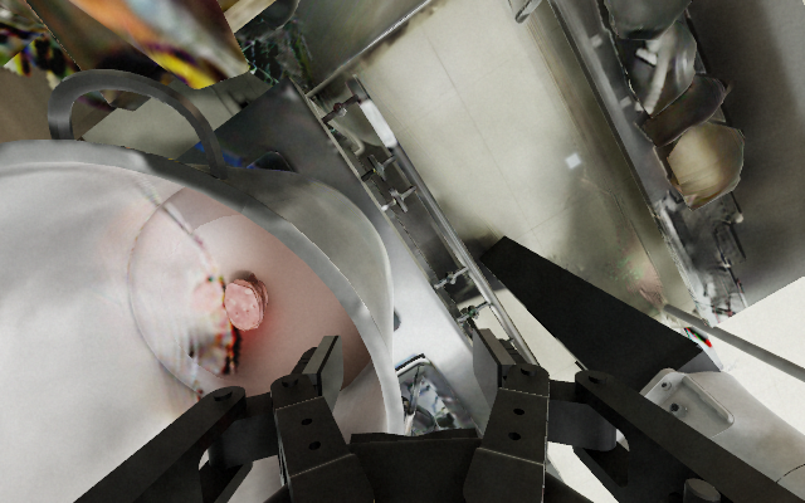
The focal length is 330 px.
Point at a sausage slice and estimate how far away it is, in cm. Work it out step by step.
Location: (238, 308)
Edges: (231, 282), (253, 326)
Apparent size = √((253 − 231)² + (326 − 282)²) = 49 px
Physical size ≈ 5.9 cm
Distance from the camera = focal length × physical size ÷ apparent size = 330 × 5.9 ÷ 49 = 39.7 cm
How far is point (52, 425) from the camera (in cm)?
31.5
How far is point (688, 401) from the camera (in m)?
0.446
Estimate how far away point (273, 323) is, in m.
0.434
